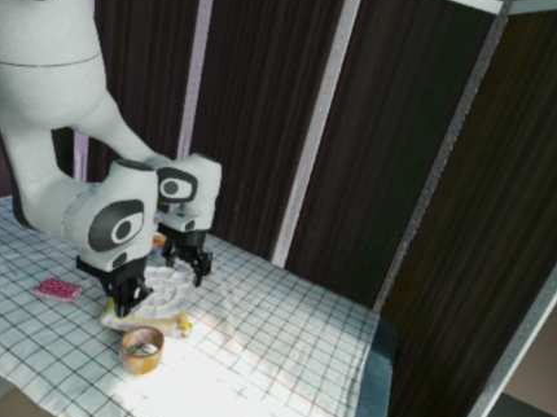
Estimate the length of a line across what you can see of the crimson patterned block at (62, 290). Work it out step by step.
Actual size ≈ 9.6 cm
Edge pixels: (39, 284), (76, 294)
Size in the image = √((76 - 39)² + (294 - 284)²) = 38 px
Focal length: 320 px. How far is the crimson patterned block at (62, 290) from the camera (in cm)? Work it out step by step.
Distance = focal length · actual size / size in the image = 320 · 9.6 / 38 = 80.8 cm
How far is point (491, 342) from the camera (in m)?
0.961
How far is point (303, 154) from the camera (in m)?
1.149
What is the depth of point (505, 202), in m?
0.954
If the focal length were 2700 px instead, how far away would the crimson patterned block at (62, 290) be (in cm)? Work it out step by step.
Distance = focal length · actual size / size in the image = 2700 · 9.6 / 38 = 682.1 cm
